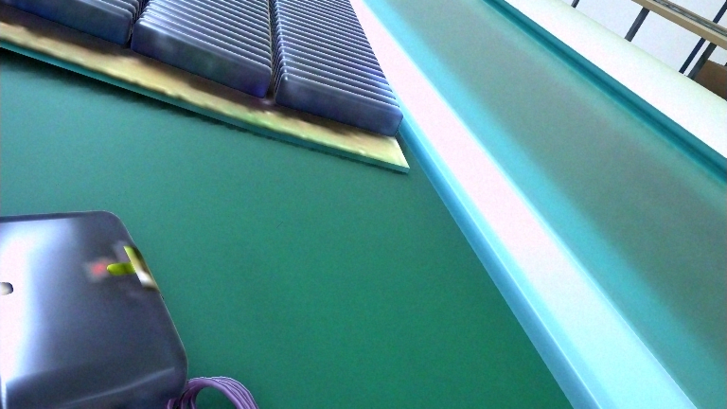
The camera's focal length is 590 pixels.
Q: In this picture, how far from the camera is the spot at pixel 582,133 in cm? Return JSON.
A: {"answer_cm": 63.6}
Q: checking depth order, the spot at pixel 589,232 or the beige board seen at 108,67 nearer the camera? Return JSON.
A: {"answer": "beige board seen at 108,67"}
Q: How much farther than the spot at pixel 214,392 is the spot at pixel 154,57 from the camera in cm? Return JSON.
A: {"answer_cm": 17.7}
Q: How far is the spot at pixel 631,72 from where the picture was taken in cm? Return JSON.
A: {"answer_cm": 104.1}
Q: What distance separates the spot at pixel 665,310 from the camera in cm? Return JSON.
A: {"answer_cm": 36.7}
